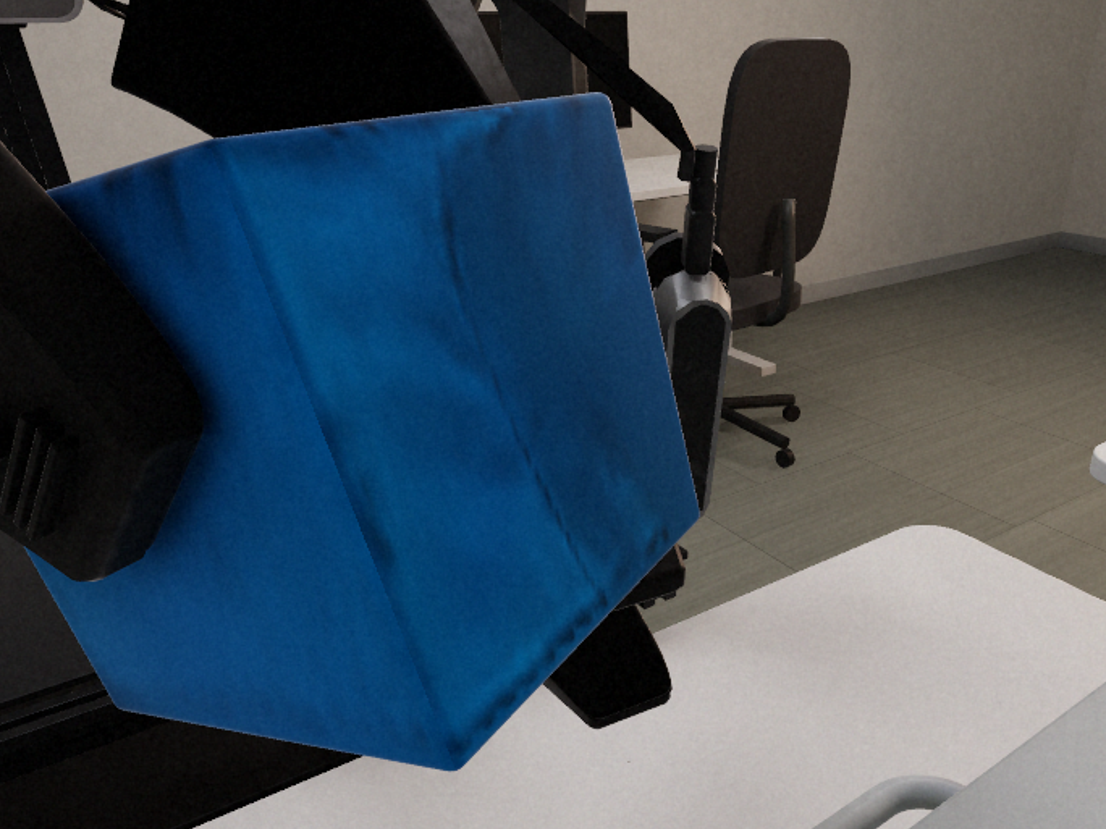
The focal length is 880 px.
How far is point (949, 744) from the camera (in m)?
0.57
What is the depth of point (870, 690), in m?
0.62
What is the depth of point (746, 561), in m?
2.17
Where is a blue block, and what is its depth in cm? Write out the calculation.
Pixel: (398, 601)
Edge pixels: (313, 126), (390, 761)
Size in pixels = √((390 − 313)² + (761 − 126)²) = 640 px
True size ≈ 4.8 cm
Depth = focal length × true size ÷ size in pixels = 880 × 4.8 ÷ 640 = 6.6 cm
